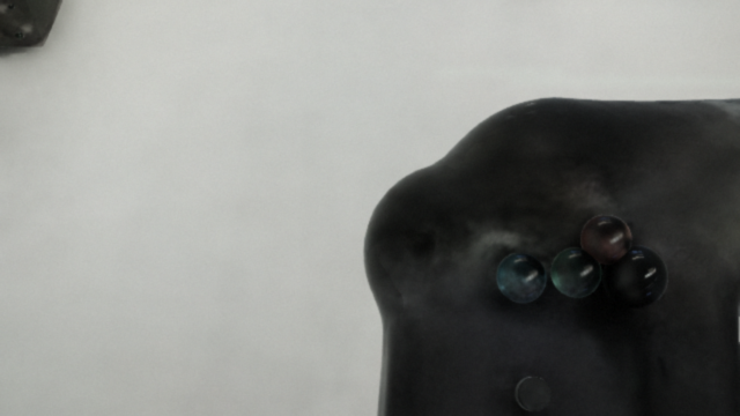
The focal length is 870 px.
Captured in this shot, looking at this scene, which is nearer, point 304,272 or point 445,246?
point 445,246

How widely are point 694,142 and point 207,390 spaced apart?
0.667ft

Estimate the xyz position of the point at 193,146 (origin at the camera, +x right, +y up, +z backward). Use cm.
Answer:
(-6.9, 2.4, -33.6)

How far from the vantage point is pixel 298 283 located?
31.9 cm

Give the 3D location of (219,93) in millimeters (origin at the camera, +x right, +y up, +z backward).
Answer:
(-60, 46, -344)

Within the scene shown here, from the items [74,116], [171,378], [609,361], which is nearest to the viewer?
[609,361]

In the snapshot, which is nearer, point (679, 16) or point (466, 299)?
point (466, 299)

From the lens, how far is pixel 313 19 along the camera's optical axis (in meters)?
0.35

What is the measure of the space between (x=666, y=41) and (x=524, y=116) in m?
0.21

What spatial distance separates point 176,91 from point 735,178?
0.24 meters

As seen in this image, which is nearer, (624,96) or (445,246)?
(445,246)

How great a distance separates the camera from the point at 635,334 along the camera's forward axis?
151 millimetres

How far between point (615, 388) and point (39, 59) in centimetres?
28.2

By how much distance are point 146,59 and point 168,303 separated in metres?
0.10

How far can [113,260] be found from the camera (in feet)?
1.06

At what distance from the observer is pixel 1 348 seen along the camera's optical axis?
31.1cm

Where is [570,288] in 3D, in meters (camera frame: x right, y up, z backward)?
(0.034, -0.014, -0.147)

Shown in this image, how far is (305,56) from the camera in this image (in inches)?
13.74

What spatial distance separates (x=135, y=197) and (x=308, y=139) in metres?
0.07

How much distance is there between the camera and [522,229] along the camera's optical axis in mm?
152

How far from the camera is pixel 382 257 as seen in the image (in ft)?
0.52

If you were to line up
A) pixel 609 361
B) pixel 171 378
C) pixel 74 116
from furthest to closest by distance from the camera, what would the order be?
pixel 74 116, pixel 171 378, pixel 609 361

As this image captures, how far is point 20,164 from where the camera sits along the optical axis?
13.14 inches
